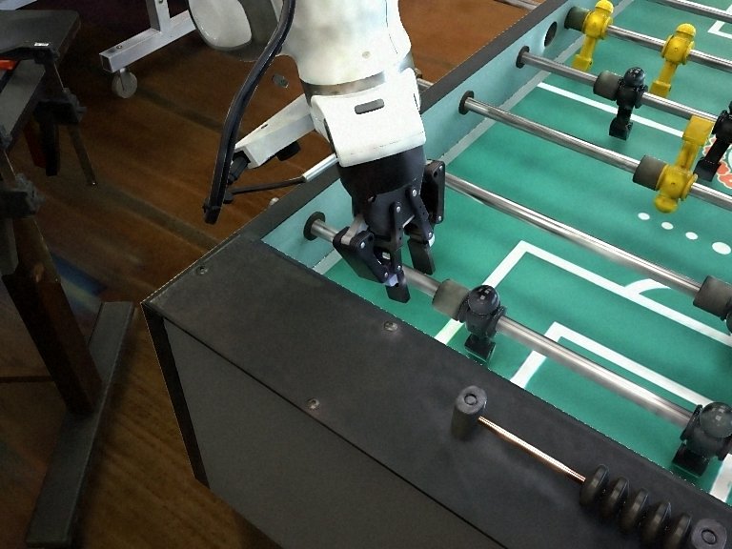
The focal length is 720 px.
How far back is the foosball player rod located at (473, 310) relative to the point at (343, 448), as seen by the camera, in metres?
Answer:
about 0.097 metres
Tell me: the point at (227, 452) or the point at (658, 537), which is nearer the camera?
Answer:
the point at (658, 537)
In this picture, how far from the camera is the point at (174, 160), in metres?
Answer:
about 2.179 metres
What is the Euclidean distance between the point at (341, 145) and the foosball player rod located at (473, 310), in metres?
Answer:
about 0.207 metres
